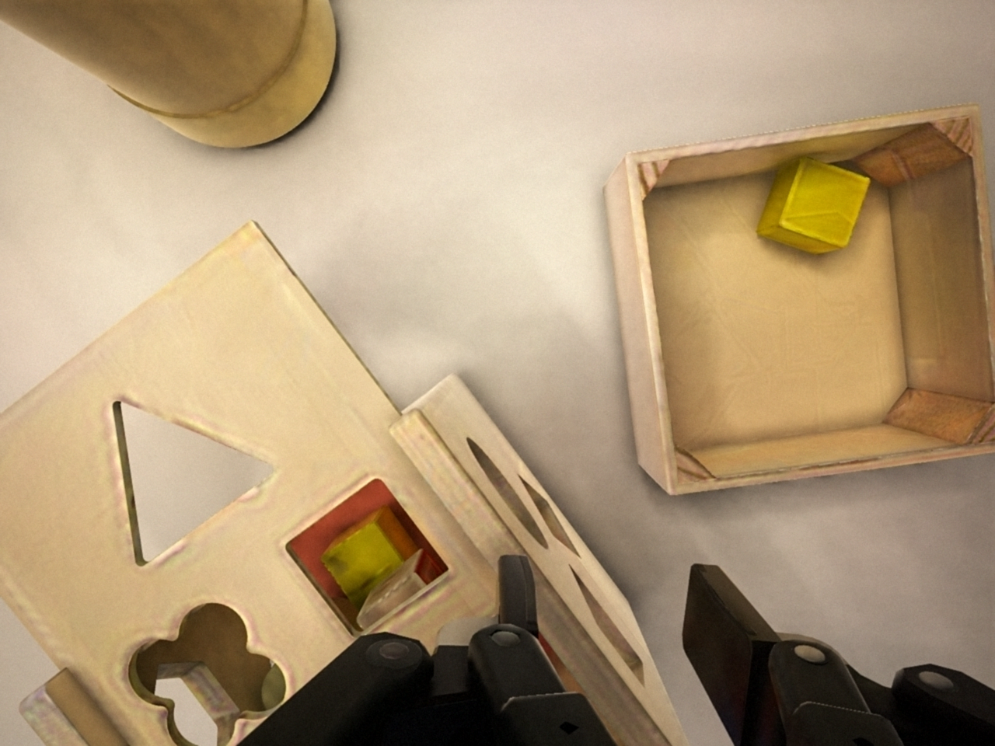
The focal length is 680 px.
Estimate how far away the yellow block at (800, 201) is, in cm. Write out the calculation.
Physical size ≈ 3.9 cm
Opposite edges: (770, 191), (856, 221)
Size in the image = √((856 − 770)² + (221 − 191)²) = 91 px
Distance = focal length × physical size / size in the image = 680 × 3.9 / 91 = 29.1 cm
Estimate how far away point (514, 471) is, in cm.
27.4
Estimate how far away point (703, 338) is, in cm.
31.5
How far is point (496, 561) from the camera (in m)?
0.184
